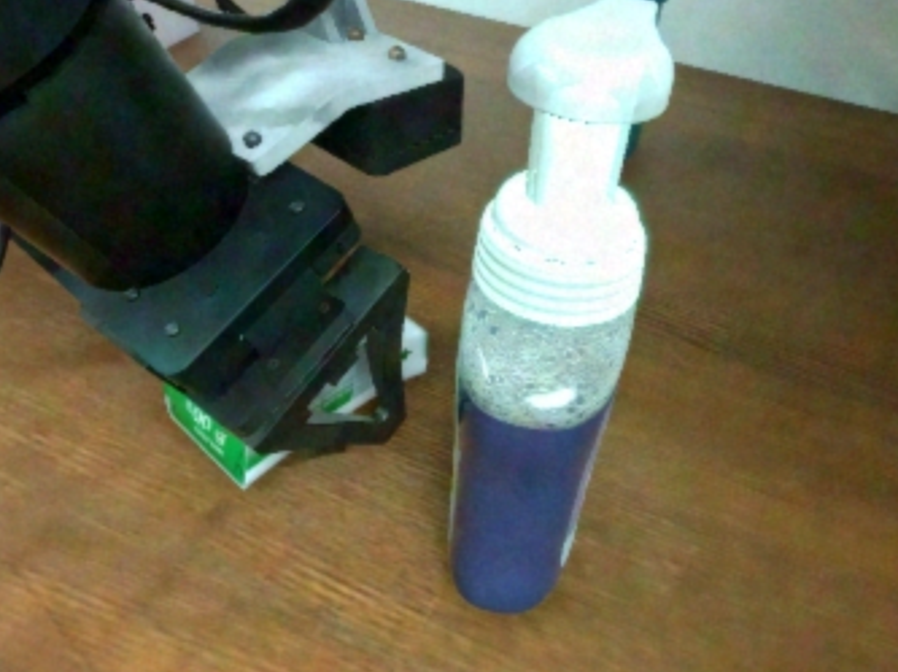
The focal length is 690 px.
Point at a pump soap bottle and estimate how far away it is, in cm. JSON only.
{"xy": [502, 535], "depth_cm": 20.1}
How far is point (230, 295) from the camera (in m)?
0.177
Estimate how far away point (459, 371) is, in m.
0.176
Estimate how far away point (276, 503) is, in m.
0.252
